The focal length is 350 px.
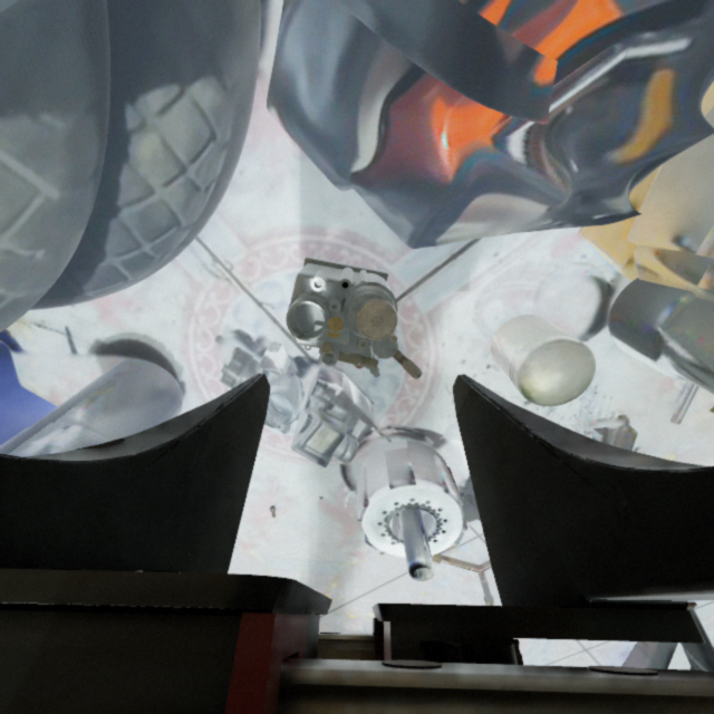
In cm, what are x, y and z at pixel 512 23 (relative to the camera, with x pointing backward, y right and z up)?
(-19.2, 8.5, 18.3)

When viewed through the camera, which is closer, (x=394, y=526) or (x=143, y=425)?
(x=143, y=425)

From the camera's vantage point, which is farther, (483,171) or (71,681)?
(483,171)

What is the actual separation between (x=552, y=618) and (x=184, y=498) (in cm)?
8.4

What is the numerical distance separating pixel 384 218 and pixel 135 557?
0.219 meters

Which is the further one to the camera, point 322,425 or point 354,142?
point 322,425

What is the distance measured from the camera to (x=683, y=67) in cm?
17.8

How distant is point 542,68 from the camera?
0.139 m

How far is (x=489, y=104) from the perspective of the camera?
5.29 inches

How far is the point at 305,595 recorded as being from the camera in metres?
0.039

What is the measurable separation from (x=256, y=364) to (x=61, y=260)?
0.150m

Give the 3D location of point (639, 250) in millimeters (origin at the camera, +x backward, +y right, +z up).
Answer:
(-271, 219, 83)

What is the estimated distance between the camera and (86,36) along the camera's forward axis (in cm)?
13.6

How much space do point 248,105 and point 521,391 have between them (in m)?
0.276

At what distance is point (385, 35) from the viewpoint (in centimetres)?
13.0

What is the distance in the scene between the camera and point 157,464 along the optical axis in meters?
0.076

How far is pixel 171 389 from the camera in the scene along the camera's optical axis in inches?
12.82

